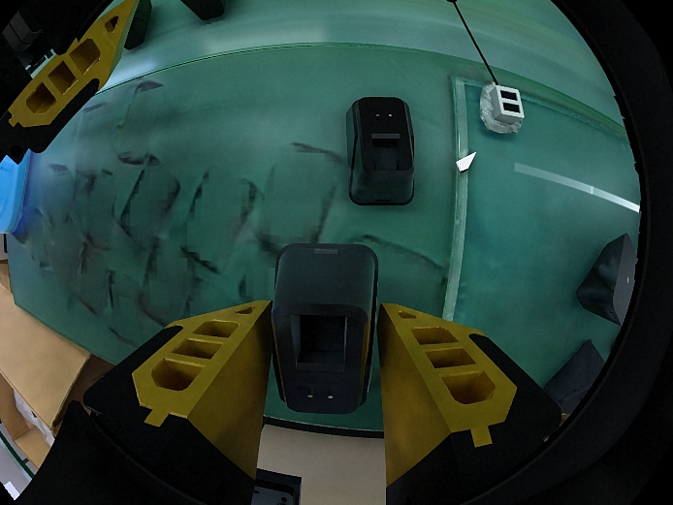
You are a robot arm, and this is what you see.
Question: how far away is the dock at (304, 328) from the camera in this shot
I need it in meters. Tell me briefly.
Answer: The dock at (304, 328) sits about 0.08 meters away.

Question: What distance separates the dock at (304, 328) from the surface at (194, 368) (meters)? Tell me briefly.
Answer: Around 0.04 meters, point to point.

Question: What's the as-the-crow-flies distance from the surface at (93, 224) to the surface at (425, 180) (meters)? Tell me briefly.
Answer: I get 0.30 meters.

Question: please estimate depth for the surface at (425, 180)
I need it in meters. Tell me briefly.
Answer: Its depth is about 0.16 meters.

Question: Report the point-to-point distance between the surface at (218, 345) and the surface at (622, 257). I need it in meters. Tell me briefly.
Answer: Close to 0.25 meters.

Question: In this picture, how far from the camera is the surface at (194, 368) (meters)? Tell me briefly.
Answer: Roughly 0.05 meters.

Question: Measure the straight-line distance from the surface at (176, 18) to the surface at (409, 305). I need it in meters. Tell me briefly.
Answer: About 0.34 meters, straight-line.

